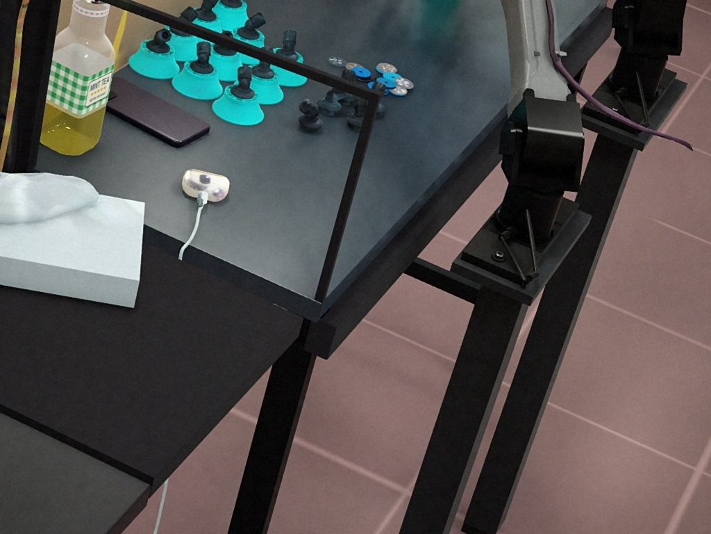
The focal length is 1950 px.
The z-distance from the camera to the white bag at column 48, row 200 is six feet.
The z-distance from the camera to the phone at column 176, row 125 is seven feet.
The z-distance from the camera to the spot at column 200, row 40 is eight feet.
